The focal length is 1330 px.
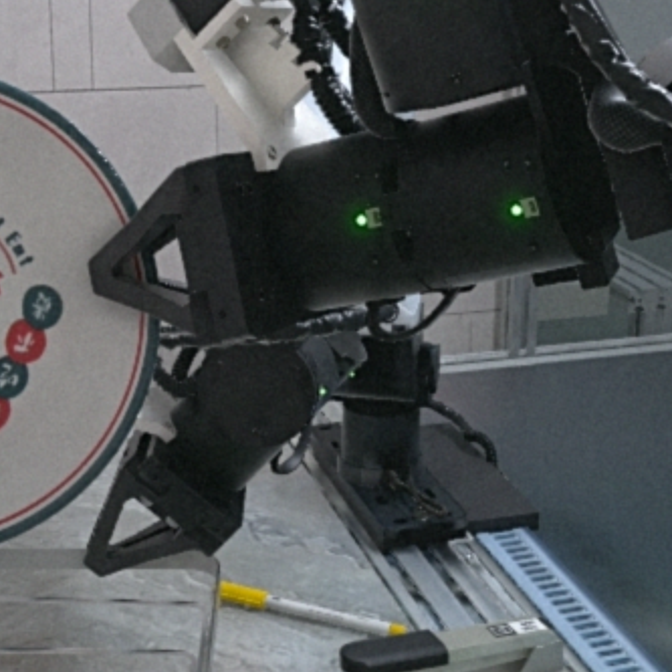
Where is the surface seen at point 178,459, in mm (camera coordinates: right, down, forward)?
(-87, 67, 731)

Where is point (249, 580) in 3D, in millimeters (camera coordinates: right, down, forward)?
(-64, 179, 987)

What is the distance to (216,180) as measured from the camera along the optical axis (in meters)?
0.452

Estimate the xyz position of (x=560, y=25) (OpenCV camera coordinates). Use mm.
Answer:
(71, -98, 418)

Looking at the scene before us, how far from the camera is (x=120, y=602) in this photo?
2.610 feet

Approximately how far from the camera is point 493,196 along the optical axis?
1.409 feet

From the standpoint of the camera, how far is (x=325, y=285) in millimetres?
473

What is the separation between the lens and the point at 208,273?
0.460 metres

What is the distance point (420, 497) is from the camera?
3.408 feet

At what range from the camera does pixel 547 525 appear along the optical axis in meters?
1.075

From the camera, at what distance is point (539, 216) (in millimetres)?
425

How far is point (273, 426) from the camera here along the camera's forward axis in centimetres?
65.6
